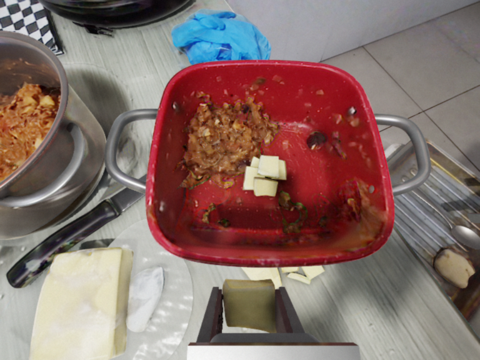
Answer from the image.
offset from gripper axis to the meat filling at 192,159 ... 7.0 cm to the left / 8.8 cm up
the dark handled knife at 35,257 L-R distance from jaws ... 25.1 cm to the left
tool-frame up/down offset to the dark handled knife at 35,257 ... 3.0 cm down
